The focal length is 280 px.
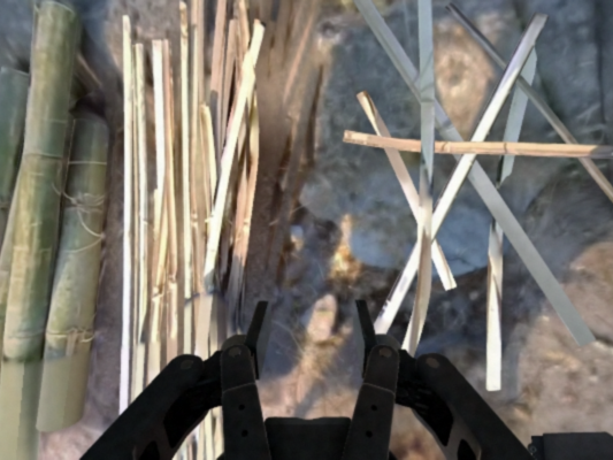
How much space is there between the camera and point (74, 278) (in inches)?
25.49

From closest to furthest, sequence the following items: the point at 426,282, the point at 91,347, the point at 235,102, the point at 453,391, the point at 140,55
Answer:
the point at 453,391
the point at 426,282
the point at 235,102
the point at 140,55
the point at 91,347

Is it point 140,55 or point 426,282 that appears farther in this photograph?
point 140,55

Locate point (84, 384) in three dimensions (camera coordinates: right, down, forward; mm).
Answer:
(-515, 361, 672)

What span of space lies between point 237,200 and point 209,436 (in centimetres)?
52.2

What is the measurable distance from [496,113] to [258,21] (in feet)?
1.673

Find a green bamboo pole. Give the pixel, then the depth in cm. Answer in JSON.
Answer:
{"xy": [44, 81], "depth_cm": 60.4}

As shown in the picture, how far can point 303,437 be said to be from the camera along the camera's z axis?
9.0cm

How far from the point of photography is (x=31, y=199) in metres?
0.606

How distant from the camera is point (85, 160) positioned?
2.188 feet

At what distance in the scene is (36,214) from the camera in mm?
611

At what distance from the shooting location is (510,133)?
54.1cm

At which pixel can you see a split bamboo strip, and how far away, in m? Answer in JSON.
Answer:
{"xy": [596, 153], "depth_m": 0.462}

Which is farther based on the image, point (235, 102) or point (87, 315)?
point (87, 315)

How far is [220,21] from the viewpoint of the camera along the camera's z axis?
0.610 metres

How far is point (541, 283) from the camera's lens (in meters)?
0.516

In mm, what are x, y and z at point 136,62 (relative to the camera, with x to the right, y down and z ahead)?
(-383, -379, 648)

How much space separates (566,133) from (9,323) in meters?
1.179

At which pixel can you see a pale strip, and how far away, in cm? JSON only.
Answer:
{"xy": [427, 74], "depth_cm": 54.5}

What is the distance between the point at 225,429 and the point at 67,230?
2.497 ft
